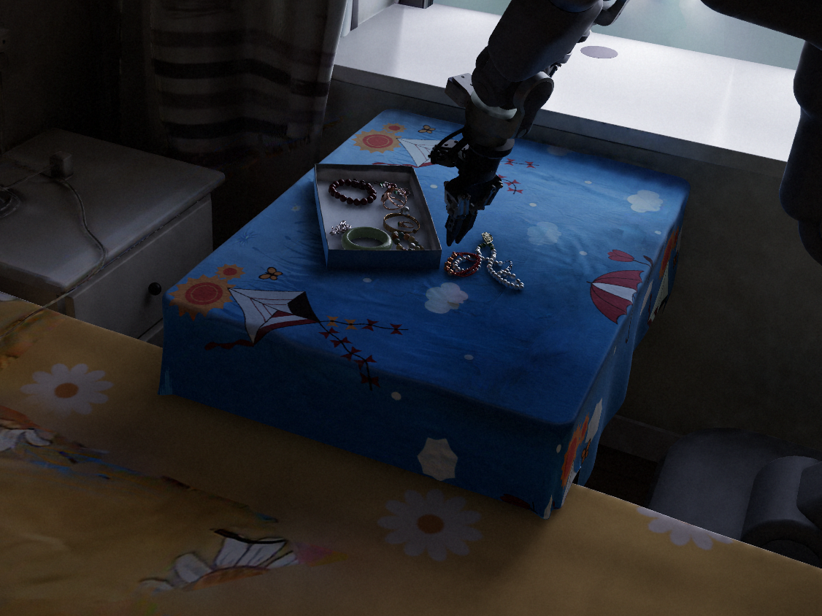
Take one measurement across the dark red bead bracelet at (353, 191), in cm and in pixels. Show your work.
True span ~ 8.5 cm
Endpoints: (328, 186), (376, 196)
Span in pixels = sqrt((376 - 328)**2 + (196 - 186)**2) = 49 px
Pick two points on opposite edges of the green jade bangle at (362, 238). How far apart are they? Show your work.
True span ~ 7.8 cm
Endpoints: (341, 238), (391, 238)
Span in pixels = 391 - 341 = 50 px
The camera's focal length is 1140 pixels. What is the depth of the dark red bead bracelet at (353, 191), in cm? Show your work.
Distance = focal length * true span / span in pixels = 1140 * 8.5 / 49 = 197.8 cm
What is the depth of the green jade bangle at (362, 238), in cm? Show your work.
Distance = focal length * true span / span in pixels = 1140 * 7.8 / 50 = 177.8 cm
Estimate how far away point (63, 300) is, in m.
2.00
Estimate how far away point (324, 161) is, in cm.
206.6
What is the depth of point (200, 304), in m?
1.64
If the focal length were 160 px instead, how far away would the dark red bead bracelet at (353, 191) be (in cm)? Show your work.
Distance = focal length * true span / span in pixels = 160 * 8.5 / 49 = 27.8 cm
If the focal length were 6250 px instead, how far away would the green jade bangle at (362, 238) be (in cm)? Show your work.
Distance = focal length * true span / span in pixels = 6250 * 7.8 / 50 = 975.0 cm
